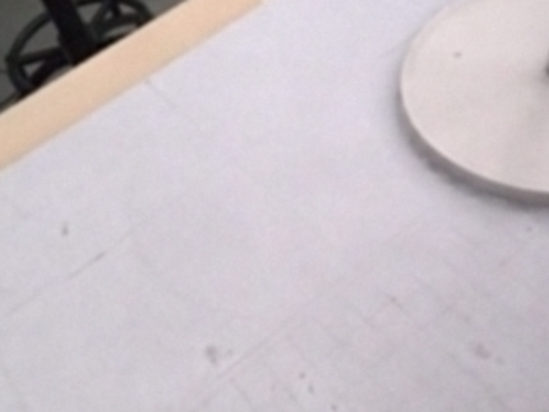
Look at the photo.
In this image, the depth of the spot at pixel 142,395 is roughly 37.4 cm.
The spot at pixel 279,247 has a depth from the camera of 41.9 cm.
Along the camera's viewing axis, the spot at pixel 81,409 is 37.7 cm out.
